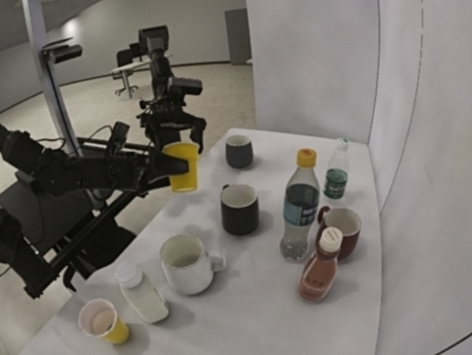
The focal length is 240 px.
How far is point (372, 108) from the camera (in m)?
0.706
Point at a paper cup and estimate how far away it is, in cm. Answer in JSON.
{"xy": [100, 312], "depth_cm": 32.8}
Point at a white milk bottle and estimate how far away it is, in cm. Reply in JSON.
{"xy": [129, 271], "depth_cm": 30.2}
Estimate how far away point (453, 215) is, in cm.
16.6
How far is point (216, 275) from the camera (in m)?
0.438
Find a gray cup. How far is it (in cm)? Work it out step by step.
Position in the image: (234, 147)
Edges: (225, 151), (252, 151)
Span in pixels = 252 - 225 = 27 px
Real span ≈ 8.5 cm
Distance = focal length × real span / span in pixels = 240 × 8.5 / 27 = 75.6 cm
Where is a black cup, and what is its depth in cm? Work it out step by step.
Position in the image: (235, 202)
Edges: (240, 183), (240, 236)
Span in pixels = 236 - 183 = 53 px
Real span ≈ 12.1 cm
Distance = focal length × real span / span in pixels = 240 × 12.1 / 53 = 54.8 cm
